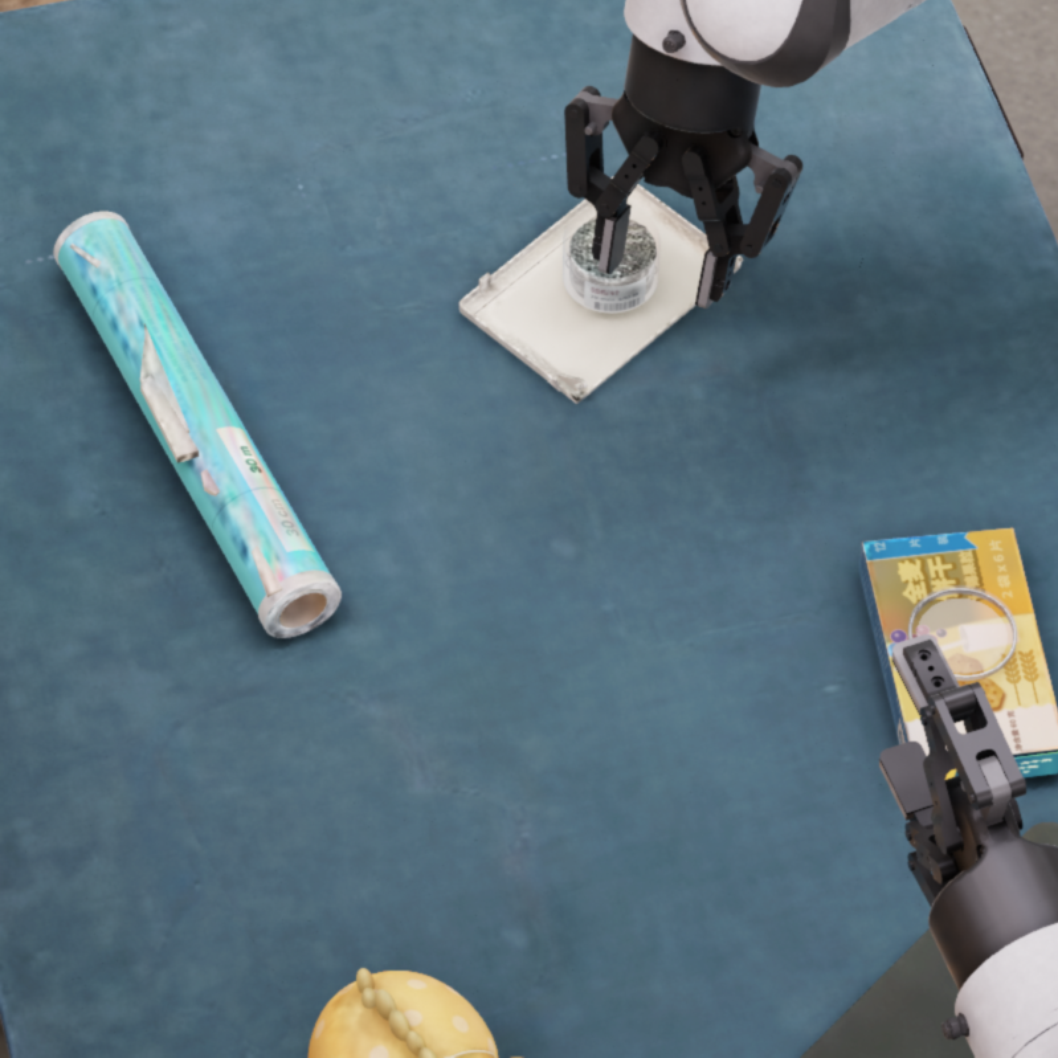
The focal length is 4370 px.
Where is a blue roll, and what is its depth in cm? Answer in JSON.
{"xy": [277, 591], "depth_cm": 238.5}
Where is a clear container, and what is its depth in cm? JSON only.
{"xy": [591, 291], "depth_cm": 255.9}
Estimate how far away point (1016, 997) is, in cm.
196.3
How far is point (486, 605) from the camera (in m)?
2.442
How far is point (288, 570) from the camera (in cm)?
239.3
